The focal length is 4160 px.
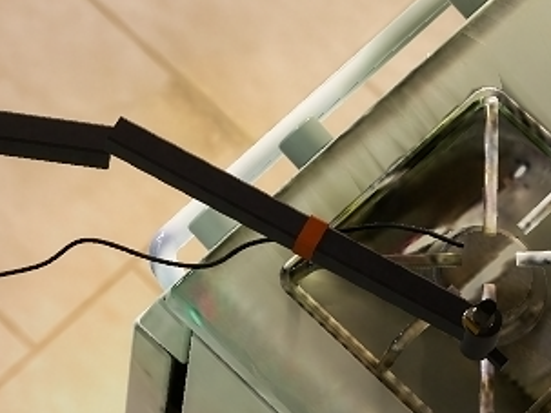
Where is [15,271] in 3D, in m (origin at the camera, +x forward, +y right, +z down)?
(3.098, -0.194, 0.049)

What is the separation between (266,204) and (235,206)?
2.1 centimetres

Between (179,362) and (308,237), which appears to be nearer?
(308,237)

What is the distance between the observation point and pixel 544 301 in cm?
316.3

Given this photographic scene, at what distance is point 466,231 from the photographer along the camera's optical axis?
3160 mm

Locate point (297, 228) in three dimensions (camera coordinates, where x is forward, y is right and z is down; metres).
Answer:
(2.844, 0.015, 0.015)

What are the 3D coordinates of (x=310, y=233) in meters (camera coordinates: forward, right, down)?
(2.841, 0.024, 0.019)

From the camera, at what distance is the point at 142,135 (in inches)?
112.46

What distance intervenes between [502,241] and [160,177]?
15.29 inches

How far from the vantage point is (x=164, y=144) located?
112.43 inches

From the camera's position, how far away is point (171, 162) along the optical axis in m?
2.851

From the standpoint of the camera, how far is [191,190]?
2858 mm

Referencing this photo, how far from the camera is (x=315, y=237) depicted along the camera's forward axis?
284.1 centimetres

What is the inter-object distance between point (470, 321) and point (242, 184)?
0.188 metres

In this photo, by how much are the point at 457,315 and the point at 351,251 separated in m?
0.084

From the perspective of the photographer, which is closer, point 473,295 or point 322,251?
point 322,251

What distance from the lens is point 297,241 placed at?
284.1 centimetres

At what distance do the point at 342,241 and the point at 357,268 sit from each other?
0.072 ft

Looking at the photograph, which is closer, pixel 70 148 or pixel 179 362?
pixel 70 148

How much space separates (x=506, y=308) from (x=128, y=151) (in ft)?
1.340

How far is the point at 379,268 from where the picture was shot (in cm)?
284.0
